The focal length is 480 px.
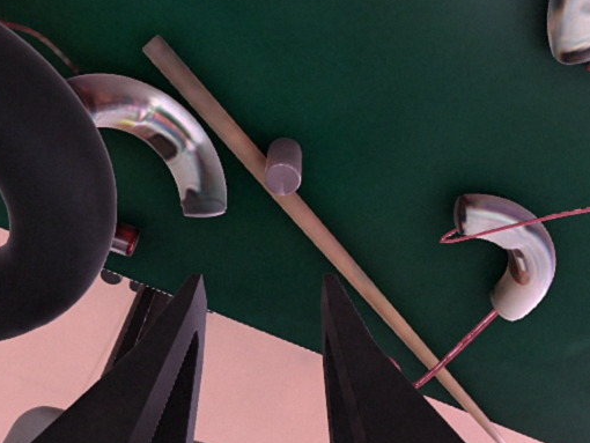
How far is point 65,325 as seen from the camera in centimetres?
125.7

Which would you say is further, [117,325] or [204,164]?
[117,325]

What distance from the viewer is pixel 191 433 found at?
4.67 inches

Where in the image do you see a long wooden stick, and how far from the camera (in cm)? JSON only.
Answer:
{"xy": [227, 132], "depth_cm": 14.8}

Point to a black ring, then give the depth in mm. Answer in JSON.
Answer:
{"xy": [56, 207], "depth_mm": 81}

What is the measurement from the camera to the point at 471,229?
0.156 metres

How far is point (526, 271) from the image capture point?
0.166m

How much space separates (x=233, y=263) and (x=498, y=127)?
103 millimetres

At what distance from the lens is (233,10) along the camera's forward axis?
0.135 meters

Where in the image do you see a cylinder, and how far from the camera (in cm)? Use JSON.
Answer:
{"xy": [280, 160], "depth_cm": 14.0}

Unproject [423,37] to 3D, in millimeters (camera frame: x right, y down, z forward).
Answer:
(36, -52, 138)

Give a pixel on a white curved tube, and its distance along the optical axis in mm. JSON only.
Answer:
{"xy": [518, 279], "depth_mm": 169}

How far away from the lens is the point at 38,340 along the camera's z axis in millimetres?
1291

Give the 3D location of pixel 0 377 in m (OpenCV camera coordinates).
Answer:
(-0.863, 0.458, 1.383)

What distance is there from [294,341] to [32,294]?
13.2 cm

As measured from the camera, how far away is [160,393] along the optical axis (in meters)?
0.090

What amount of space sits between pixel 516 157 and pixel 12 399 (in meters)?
1.685

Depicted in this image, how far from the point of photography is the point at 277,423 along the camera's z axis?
4.840 ft

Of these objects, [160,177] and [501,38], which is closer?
[501,38]

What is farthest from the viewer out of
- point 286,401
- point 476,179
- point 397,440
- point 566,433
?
point 286,401

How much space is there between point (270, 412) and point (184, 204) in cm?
142.2
